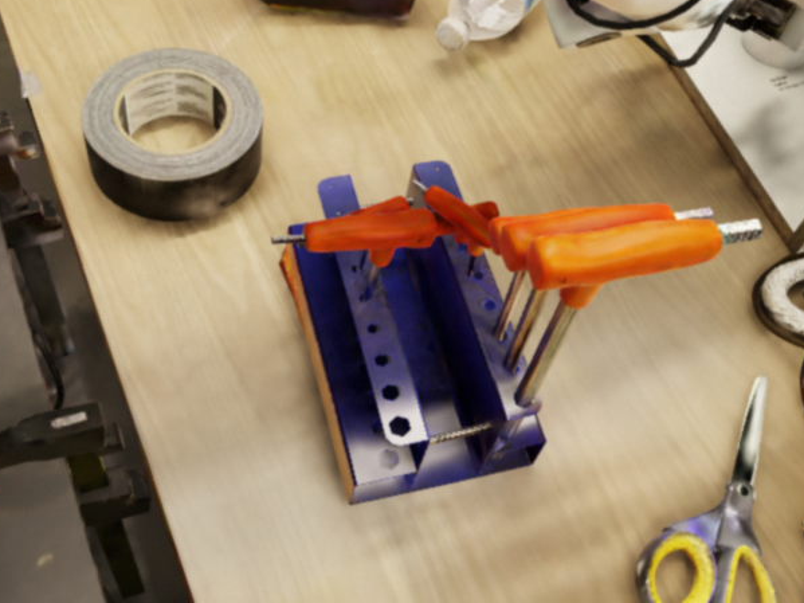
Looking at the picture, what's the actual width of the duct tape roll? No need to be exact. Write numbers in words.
Twelve centimetres.
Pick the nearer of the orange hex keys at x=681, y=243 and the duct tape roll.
The orange hex keys.
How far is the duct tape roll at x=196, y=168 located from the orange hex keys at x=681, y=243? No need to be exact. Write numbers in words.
Thirty-six centimetres.
